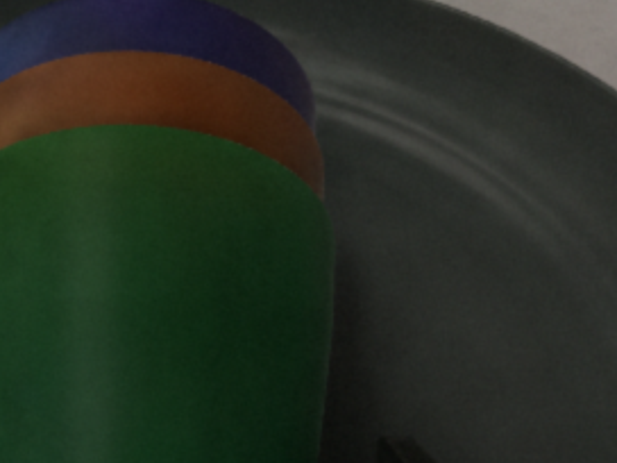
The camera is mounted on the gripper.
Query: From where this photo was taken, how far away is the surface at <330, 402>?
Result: I'd say 20.9 centimeters.
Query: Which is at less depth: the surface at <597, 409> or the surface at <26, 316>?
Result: I'd say the surface at <26, 316>.
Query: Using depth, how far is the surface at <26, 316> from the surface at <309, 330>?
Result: 4.6 centimeters or so.
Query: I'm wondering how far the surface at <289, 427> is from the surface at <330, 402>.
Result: It comes to 6.3 centimeters.
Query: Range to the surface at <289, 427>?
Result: The camera is 14.7 centimeters from the surface at <289, 427>.
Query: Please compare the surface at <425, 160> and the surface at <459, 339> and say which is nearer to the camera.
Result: Should be the surface at <459, 339>.
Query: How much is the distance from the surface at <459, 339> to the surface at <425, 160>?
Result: The distance is about 5.9 centimeters.
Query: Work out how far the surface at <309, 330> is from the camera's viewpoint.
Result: The surface at <309, 330> sits about 15.8 centimeters away.
